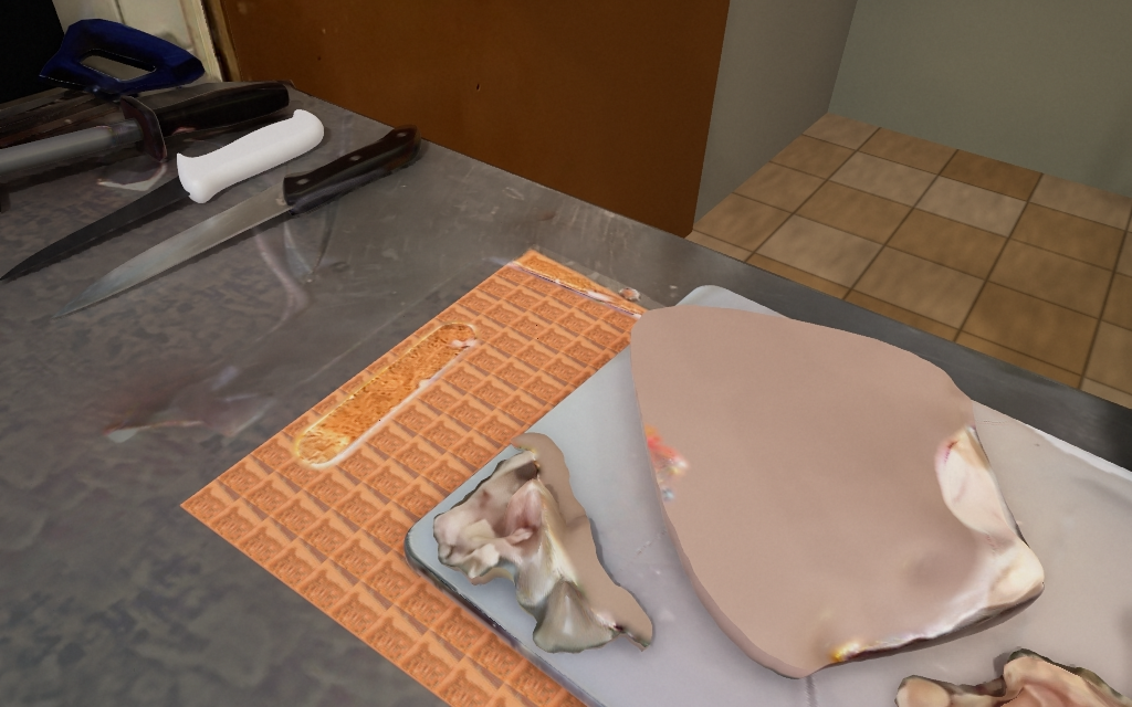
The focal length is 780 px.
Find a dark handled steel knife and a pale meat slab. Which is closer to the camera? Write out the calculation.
Dark handled steel knife: at (160, 259), depth ≈ 55.0 cm
Pale meat slab: at (905, 533), depth ≈ 35.5 cm
Compare the depths: 35.5 < 55.0
Answer: pale meat slab
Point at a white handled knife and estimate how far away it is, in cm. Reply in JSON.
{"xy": [295, 137], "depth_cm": 67.7}
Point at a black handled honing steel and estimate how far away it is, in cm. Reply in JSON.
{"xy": [146, 132], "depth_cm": 65.5}
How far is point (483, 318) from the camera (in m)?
0.519
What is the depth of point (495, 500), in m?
0.385
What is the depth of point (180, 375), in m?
0.467
